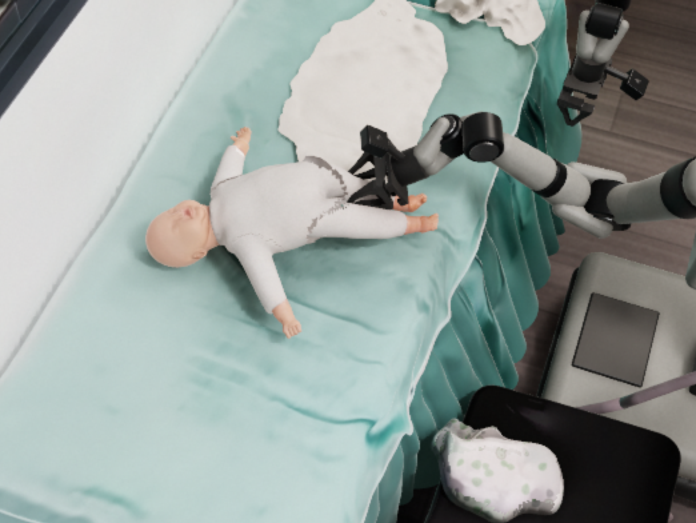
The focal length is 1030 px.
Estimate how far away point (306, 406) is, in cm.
164.1
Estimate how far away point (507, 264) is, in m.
2.14
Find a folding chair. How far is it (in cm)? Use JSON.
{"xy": [607, 451], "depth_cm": 184.9}
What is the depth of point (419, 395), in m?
1.82
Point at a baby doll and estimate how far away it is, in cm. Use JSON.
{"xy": [280, 222], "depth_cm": 167.7}
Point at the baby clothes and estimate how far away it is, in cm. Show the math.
Location: (514, 482)
Edge pixels: (433, 451), (561, 500)
Apparent size = sqrt((561 - 433)^2 + (500 - 451)^2) = 137 px
True size ≈ 23.4 cm
Distance from the camera = focal length * true size / apparent size = 1030 * 23.4 / 137 = 175.9 cm
